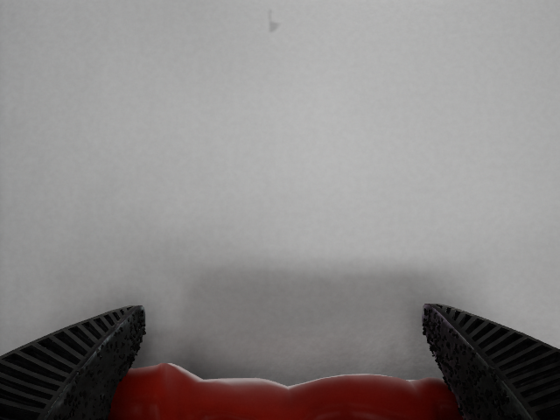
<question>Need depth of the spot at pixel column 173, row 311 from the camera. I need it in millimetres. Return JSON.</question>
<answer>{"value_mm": 169}</answer>
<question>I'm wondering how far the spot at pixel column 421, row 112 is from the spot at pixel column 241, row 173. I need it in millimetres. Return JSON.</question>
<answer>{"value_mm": 73}</answer>
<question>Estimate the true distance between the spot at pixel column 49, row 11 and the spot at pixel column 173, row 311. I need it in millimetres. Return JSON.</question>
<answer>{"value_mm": 127}</answer>
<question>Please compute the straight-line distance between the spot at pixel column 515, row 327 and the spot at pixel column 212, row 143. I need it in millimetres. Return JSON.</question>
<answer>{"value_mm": 133}</answer>
